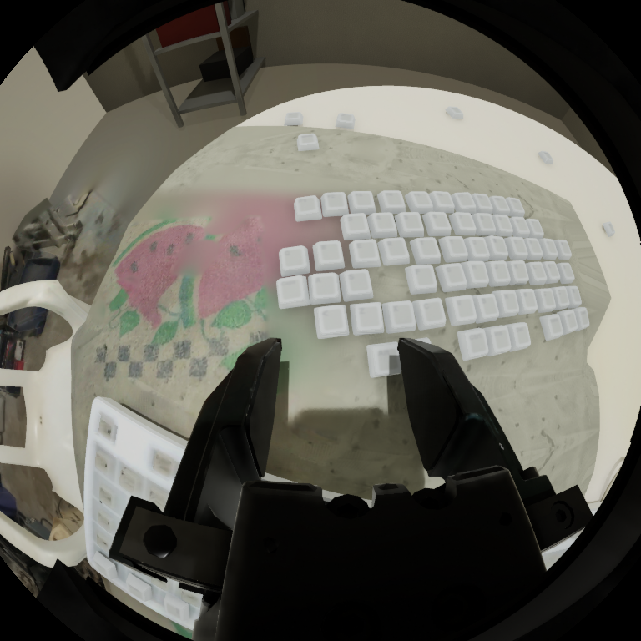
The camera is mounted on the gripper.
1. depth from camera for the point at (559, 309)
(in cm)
13.6 cm
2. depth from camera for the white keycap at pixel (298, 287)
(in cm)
13.5 cm
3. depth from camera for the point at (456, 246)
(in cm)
14.3 cm
